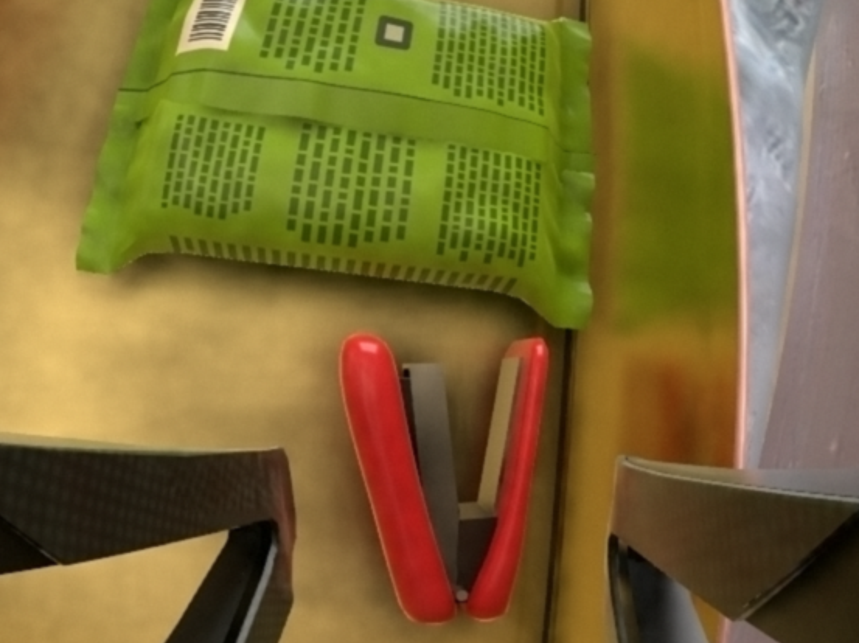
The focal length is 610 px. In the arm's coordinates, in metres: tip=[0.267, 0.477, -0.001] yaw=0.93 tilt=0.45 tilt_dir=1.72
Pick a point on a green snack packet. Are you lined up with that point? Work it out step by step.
Green snack packet: at (267, 73)
Spot straight below the gripper: (400, 468)
Gap right in the image: about -0.033 m
Gap up in the image: about 0.080 m
Image right, in the arm's axes = (cos(yaw), sin(yaw)) = (cos(0.93), sin(0.93)) = (0.598, 0.802)
Image up, in the arm's axes = (-sin(yaw), cos(yaw)) = (-0.802, 0.598)
Move = gap right * image right + gap up * image up = -0.033 * (0.598, 0.802) + 0.080 * (-0.802, 0.598) = (-0.084, 0.021) m
New position = tip + move = (0.267, 0.477) + (-0.084, 0.021) = (0.183, 0.498) m
Length of the move = sqrt((-0.084)^2 + 0.021^2) = 0.087 m
Lined up (within 0.02 m)? 0.087 >= 0.02, so no
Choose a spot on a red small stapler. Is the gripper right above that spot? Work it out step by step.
Red small stapler: at (480, 539)
Spot straight below the gripper: (400, 468)
Gap right in the image: about 0.017 m
Gap up in the image: about -0.016 m
Image right, in the arm's axes = (cos(yaw), sin(yaw)) = (cos(0.93), sin(0.93)) = (0.598, 0.802)
Image up, in the arm's axes = (-sin(yaw), cos(yaw)) = (-0.802, 0.598)
Move = gap right * image right + gap up * image up = 0.017 * (0.598, 0.802) + (-0.016) * (-0.802, 0.598) = (0.023, 0.004) m
New position = tip + move = (0.267, 0.477) + (0.023, 0.004) = (0.290, 0.481) m
Length of the move = sqrt(0.023^2 + 0.004^2) = 0.023 m
Lined up (within 0.02 m)? 0.023 >= 0.02, so no
